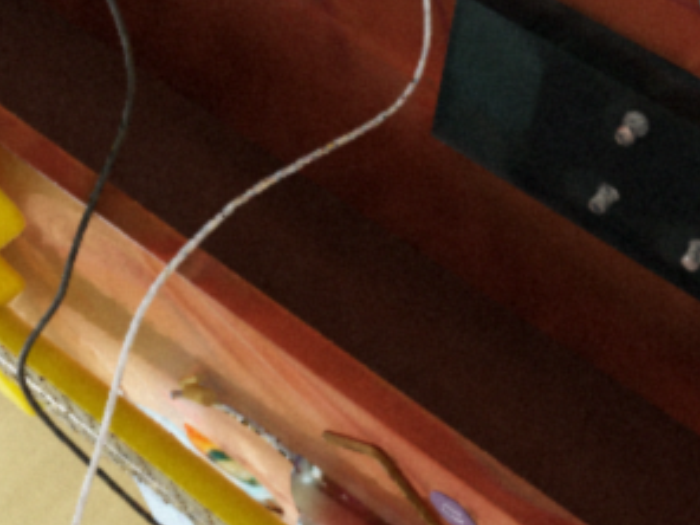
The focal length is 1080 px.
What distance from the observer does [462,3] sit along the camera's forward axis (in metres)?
0.613

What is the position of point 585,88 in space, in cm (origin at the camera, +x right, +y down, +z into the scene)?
(12.9, -9.5, 58.8)

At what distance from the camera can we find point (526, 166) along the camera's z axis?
0.651m

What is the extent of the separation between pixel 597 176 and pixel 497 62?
0.087 meters

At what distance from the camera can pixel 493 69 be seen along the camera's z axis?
625 millimetres

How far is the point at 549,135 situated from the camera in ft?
2.048

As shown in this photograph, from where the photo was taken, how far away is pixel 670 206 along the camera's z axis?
59.4 cm

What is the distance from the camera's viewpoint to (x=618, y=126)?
0.587 meters

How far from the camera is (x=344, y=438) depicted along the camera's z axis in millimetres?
494

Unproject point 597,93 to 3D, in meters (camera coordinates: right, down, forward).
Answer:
(0.134, -0.092, 0.584)

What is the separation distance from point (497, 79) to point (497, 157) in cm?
5.5

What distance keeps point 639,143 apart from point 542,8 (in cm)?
9.3

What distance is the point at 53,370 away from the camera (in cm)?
57.1

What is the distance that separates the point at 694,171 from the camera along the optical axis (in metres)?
0.570

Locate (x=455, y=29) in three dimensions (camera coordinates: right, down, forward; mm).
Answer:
(61, -134, 627)
